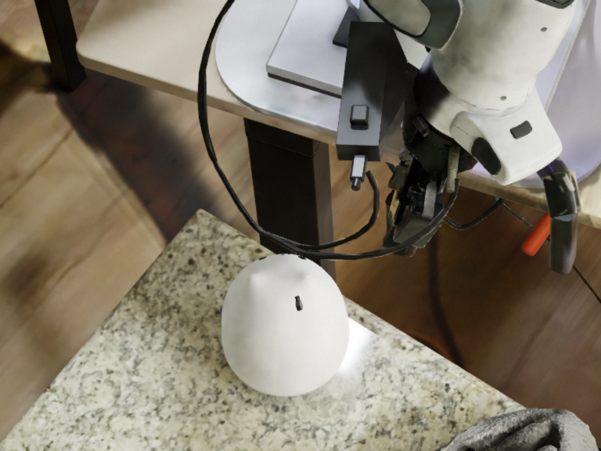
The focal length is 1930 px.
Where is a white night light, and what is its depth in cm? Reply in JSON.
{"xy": [252, 306], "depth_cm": 174.2}
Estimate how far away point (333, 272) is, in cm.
249.5
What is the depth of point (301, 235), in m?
2.348
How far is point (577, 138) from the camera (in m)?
1.903
